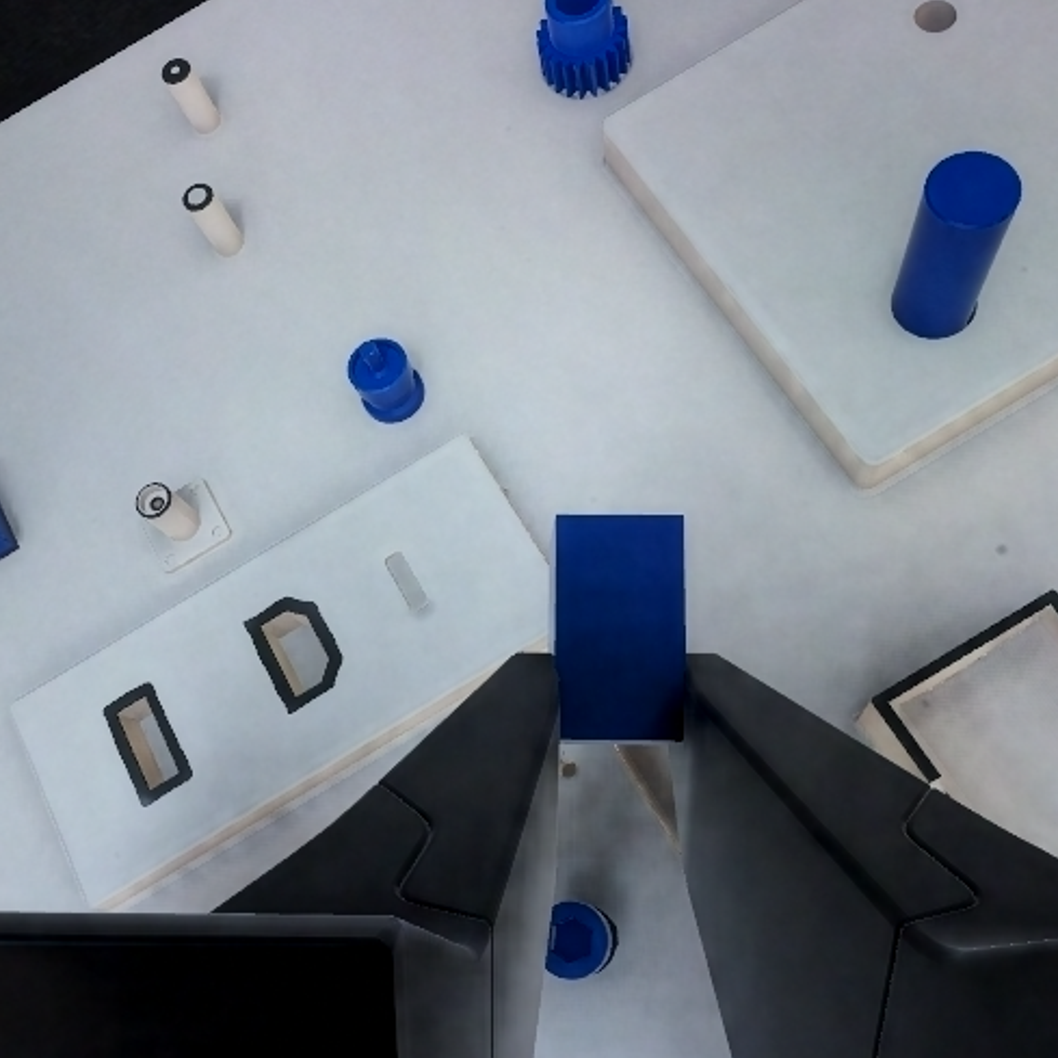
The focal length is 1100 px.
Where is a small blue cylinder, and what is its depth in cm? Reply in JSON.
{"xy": [390, 375], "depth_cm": 24.2}
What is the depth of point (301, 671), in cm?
24.2
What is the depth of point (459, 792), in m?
0.072
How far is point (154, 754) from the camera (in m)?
0.241
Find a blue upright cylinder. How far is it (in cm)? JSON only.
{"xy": [959, 187], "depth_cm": 19.2}
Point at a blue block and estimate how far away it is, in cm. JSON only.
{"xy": [624, 615], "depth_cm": 10.1}
